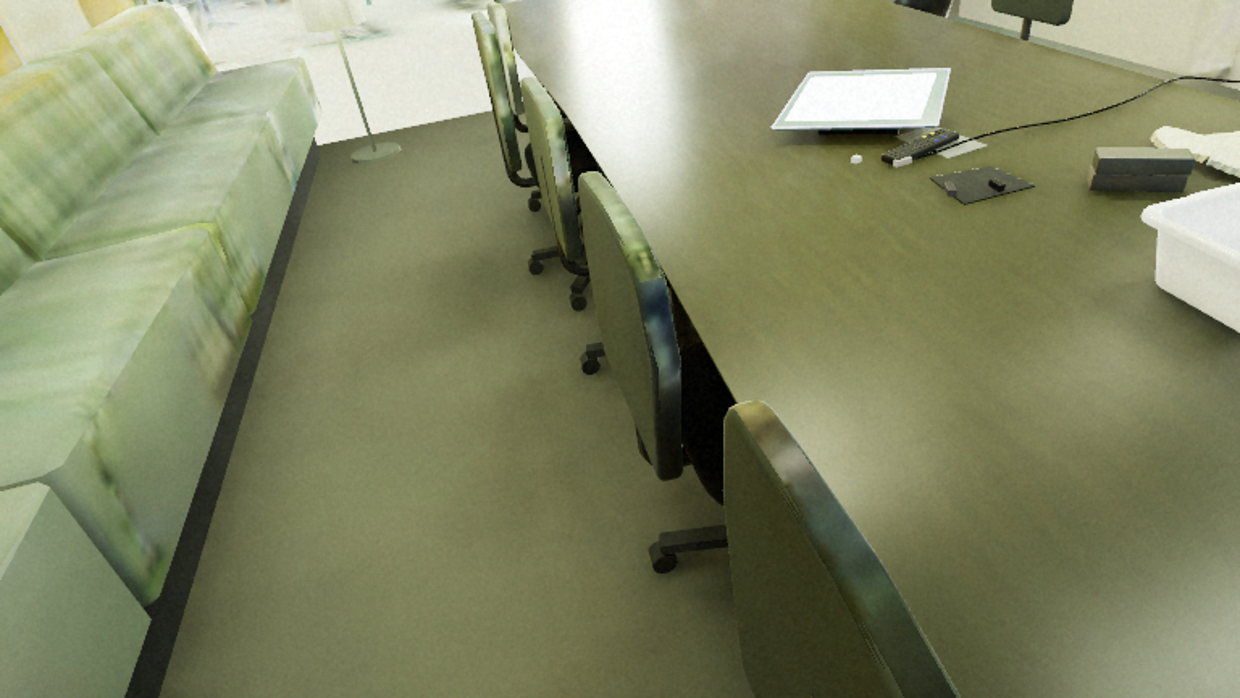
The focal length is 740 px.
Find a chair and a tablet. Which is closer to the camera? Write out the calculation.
Chair: pixel (672, 419), depth ≈ 102.4 cm
Tablet: pixel (854, 105), depth ≈ 153.3 cm
Depths: 102.4 < 153.3
Closer: chair
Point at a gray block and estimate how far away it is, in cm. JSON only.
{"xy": [1145, 159], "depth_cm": 116.0}
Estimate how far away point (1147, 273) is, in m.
1.000
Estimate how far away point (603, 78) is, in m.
2.170
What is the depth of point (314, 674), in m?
1.499
